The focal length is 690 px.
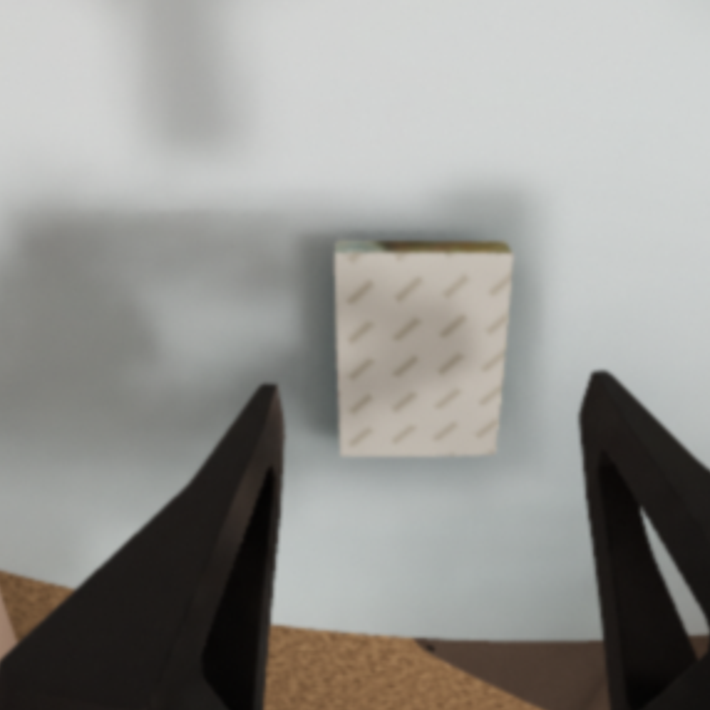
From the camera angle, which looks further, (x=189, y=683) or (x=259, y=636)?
(x=259, y=636)

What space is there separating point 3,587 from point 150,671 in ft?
5.013

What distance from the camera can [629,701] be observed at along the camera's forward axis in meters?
0.103

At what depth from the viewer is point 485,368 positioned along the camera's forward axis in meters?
0.148

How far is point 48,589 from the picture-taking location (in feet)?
4.270

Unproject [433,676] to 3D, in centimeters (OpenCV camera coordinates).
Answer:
(15.9, 69.3, 137.0)

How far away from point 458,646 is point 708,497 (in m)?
0.746

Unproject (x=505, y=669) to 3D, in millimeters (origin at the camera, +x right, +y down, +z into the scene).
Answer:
(166, 363, 725)

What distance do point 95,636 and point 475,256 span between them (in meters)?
0.099

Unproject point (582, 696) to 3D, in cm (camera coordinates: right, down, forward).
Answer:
(24.3, 38.4, 67.4)

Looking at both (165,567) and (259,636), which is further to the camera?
(259,636)

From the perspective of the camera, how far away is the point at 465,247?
0.455 ft

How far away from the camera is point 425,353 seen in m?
0.146

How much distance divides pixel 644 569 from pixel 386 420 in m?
0.066

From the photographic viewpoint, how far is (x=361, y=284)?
0.457ft

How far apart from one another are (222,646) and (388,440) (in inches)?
2.47

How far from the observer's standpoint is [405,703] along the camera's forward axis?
1424mm

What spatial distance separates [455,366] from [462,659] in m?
0.715

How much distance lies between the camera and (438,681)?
137.9 cm

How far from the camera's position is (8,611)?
135.6 cm
